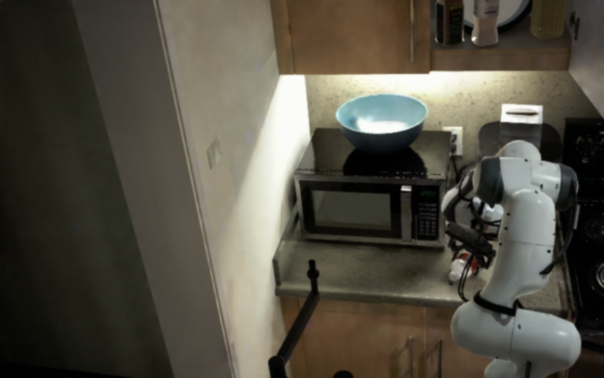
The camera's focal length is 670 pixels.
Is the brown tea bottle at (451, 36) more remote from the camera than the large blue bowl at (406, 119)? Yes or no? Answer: No.
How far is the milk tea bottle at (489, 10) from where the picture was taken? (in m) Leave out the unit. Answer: 1.86
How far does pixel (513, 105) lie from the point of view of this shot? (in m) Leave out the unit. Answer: 2.09
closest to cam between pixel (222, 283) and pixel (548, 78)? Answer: pixel (222, 283)
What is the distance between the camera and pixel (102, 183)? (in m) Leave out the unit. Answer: 2.44
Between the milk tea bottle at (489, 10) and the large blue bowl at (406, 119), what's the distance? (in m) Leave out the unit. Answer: 0.51
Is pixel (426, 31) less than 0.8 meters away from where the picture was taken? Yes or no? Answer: No.
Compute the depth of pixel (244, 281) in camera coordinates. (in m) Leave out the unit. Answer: 1.82
